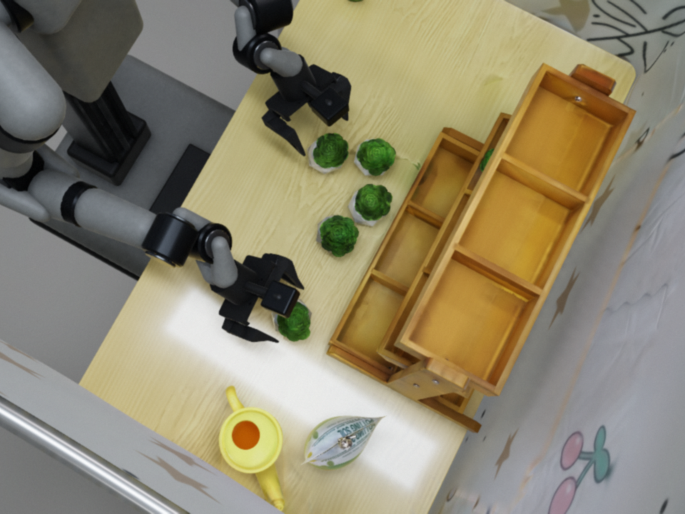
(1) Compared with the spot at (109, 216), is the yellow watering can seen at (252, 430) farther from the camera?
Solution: Yep
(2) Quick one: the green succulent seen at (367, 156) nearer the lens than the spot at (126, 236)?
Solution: Nope
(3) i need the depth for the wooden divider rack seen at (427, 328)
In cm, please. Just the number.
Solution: 103.4
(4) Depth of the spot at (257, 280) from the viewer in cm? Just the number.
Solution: 121.1
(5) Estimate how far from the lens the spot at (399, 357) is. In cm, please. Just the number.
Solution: 114.5
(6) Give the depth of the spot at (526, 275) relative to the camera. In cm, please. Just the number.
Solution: 105.7
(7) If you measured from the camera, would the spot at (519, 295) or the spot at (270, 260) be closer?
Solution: spot at (519, 295)
